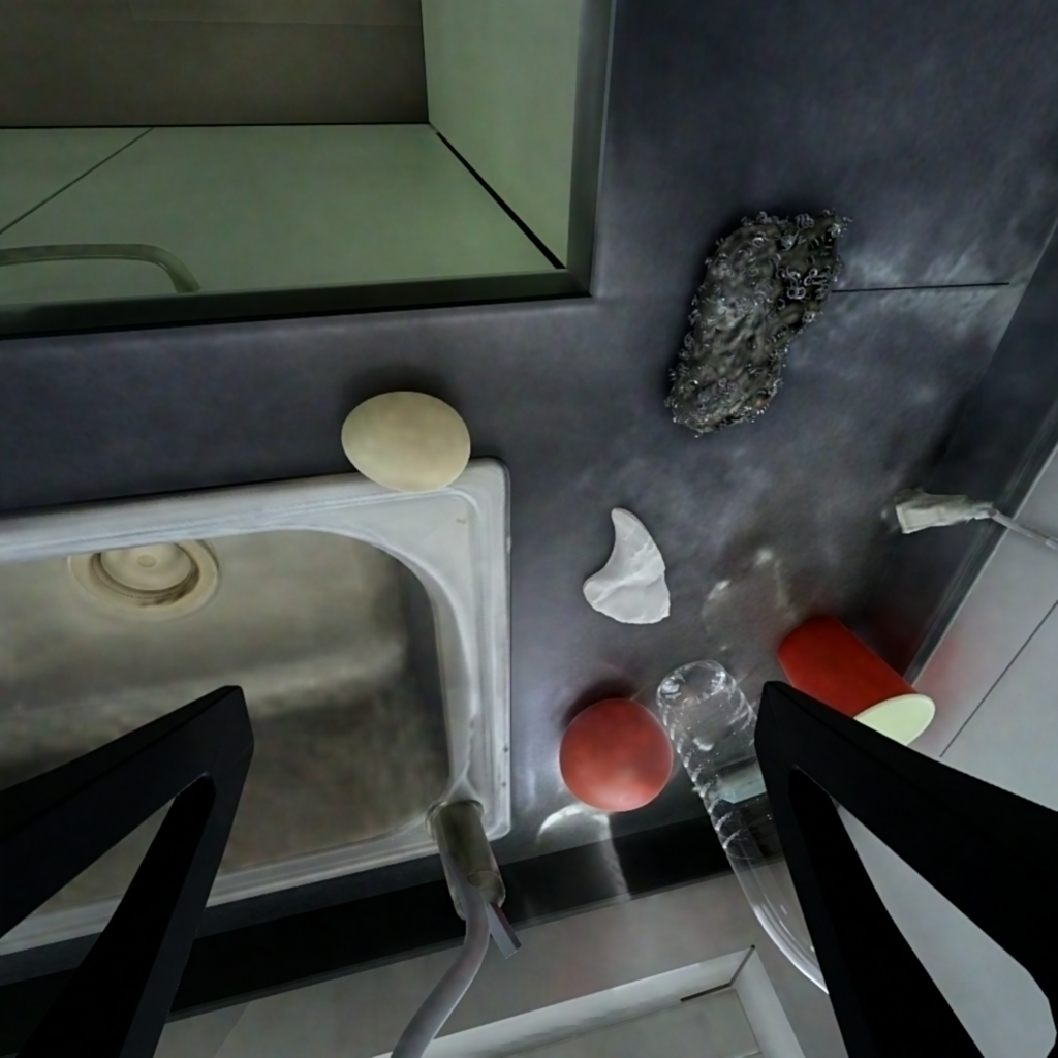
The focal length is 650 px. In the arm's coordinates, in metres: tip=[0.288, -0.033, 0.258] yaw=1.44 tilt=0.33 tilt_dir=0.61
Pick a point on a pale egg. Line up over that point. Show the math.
Pale egg: pixel (419, 429)
Spot straight below the gripper: (401, 306)
Error right in the picture ≈ 0.000 m
Error up in the picture ≈ -0.036 m
Picture right, in the arm's axes = (cos(yaw), sin(yaw)) = (cos(1.44), sin(1.44)) = (0.130, 0.991)
Picture up, in the arm's axes = (-sin(yaw), cos(yaw)) = (-0.991, 0.130)
Move = error right × picture right + error up × picture up = 0.000 × (0.130, 0.991) + (-0.036) × (-0.991, 0.130) = (0.036, -0.005) m
Goal = tip + move = (0.288, -0.033) + (0.036, -0.005) = (0.324, -0.038) m
Length of the move = √(0.036² + (-0.005)²) = 0.036 m
Lined up already (within 0.02 m)? 0.036 ≥ 0.02, so no
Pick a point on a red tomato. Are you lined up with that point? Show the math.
Red tomato: pixel (609, 775)
Spot straight below the gripper: (401, 306)
Error right in the picture ≈ 0.095 m
Error up in the picture ≈ -0.299 m
Picture right, in the arm's axes = (cos(yaw), sin(yaw)) = (cos(1.44), sin(1.44)) = (0.130, 0.991)
Picture up, in the arm's axes = (-sin(yaw), cos(yaw)) = (-0.991, 0.130)
Move = error right × picture right + error up × picture up = 0.095 × (0.130, 0.991) + (-0.299) × (-0.991, 0.130) = (0.309, 0.055) m
Goal = tip + move = (0.288, -0.033) + (0.309, 0.055) = (0.597, 0.022) m
Length of the move = √(0.309² + 0.055²) = 0.314 m
Lined up (within 0.02 m)? 0.314 ≥ 0.02, so no
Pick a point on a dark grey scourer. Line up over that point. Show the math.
Dark grey scourer: pixel (790, 272)
Spot straight below the gripper: (401, 306)
Error right in the picture ≈ 0.163 m
Error up in the picture ≈ 0.010 m
Picture right, in the arm's axes = (cos(yaw), sin(yaw)) = (cos(1.44), sin(1.44)) = (0.130, 0.991)
Picture up, in the arm's axes = (-sin(yaw), cos(yaw)) = (-0.991, 0.130)
Move = error right × picture right + error up × picture up = 0.163 × (0.130, 0.991) + 0.010 × (-0.991, 0.130) = (0.011, 0.163) m
Goal = tip + move = (0.288, -0.033) + (0.011, 0.163) = (0.299, 0.130) m
Length of the move = √(0.011² + 0.163²) = 0.163 m
Lined up already (within 0.02 m)? 0.163 ≥ 0.02, so no
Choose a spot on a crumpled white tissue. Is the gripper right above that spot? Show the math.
Crumpled white tissue: pixel (640, 594)
Spot straight below the gripper: (401, 306)
Error right in the picture ≈ 0.119 m
Error up in the picture ≈ -0.178 m
Picture right, in the arm's axes = (cos(yaw), sin(yaw)) = (cos(1.44), sin(1.44)) = (0.130, 0.991)
Picture up, in the arm's axes = (-sin(yaw), cos(yaw)) = (-0.991, 0.130)
Move = error right × picture right + error up × picture up = 0.119 × (0.130, 0.991) + (-0.178) × (-0.991, 0.130) = (0.192, 0.095) m
Goal = tip + move = (0.288, -0.033) + (0.192, 0.095) = (0.480, 0.062) m
Length of the move = √(0.192² + 0.095²) = 0.214 m
Lined up (within 0.02 m)? 0.214 ≥ 0.02, so no
